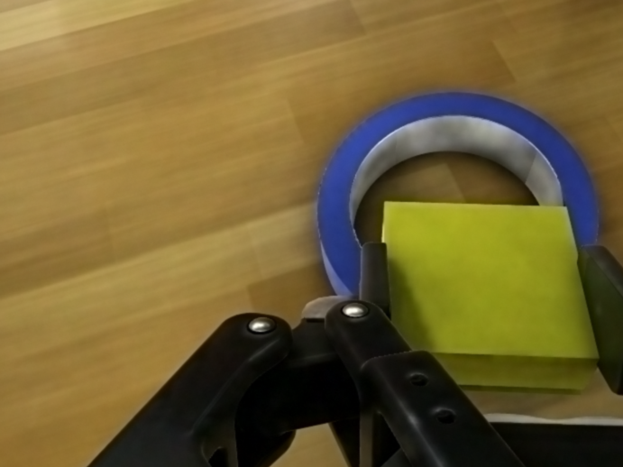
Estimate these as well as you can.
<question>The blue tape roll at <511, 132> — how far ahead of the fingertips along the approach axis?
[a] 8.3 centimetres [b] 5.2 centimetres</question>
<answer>a</answer>
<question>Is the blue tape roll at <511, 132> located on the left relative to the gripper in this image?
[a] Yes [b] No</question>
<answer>b</answer>
